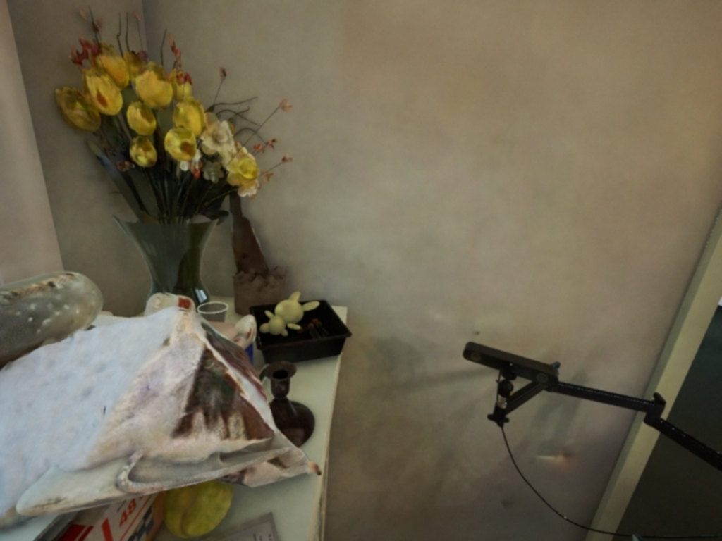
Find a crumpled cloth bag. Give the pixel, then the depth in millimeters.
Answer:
(77,389), 227 millimeters

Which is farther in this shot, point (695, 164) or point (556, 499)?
point (556, 499)

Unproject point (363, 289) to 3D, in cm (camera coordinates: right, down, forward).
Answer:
(0.6, 4.9, 80.8)

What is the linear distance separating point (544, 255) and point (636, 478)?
80.5cm

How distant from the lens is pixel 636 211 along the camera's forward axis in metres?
0.727

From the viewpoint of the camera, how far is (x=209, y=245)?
0.780 m

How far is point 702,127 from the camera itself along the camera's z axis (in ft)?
2.194

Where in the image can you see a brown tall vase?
(254,273)

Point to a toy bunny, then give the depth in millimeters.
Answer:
[279, 320], 632 millimeters

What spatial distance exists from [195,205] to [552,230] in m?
0.814

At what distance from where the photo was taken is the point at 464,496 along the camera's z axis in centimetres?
102.4

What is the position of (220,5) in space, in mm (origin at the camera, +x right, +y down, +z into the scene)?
(-286, -538, 627)

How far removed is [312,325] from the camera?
0.684 meters

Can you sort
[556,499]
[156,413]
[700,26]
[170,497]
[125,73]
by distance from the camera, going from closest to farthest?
[156,413] → [170,497] → [125,73] → [700,26] → [556,499]

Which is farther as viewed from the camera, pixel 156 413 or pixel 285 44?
pixel 285 44

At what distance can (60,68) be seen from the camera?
0.479 m

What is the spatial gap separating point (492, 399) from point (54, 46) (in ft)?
3.913

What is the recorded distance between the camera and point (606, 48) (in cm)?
63.2

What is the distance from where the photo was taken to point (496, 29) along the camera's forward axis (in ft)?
2.060

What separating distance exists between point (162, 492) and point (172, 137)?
0.425 meters
